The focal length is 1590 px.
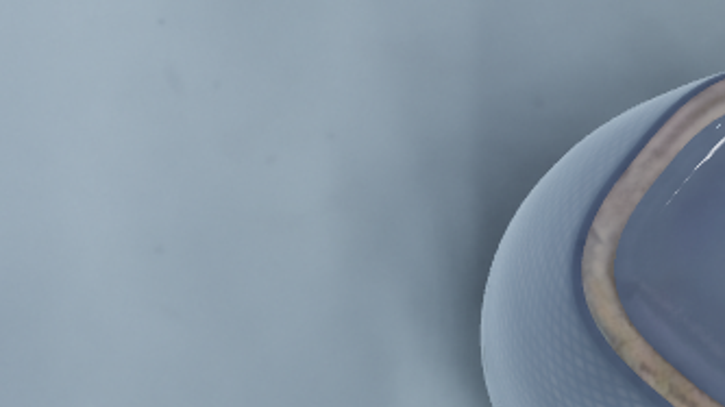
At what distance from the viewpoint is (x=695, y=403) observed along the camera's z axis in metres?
0.182

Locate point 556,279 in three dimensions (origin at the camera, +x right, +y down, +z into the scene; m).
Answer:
(0.024, 0.009, 0.194)

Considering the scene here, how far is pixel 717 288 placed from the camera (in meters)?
0.187

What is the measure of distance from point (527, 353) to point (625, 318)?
3.1 centimetres

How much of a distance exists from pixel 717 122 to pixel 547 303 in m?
0.031

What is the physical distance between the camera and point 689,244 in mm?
188

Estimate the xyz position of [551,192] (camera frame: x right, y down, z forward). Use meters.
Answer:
(0.026, -0.001, 0.214)

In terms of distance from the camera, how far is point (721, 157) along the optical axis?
18.9 cm

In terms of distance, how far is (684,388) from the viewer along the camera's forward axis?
182 mm

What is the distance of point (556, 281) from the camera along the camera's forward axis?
194mm

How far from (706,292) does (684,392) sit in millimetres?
13

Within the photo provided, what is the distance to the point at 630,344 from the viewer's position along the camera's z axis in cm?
18.4

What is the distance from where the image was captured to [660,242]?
0.617 ft

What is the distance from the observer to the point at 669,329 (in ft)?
0.610

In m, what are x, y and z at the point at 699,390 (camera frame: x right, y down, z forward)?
(0.039, 0.022, 0.183)

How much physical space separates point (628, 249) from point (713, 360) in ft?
0.054
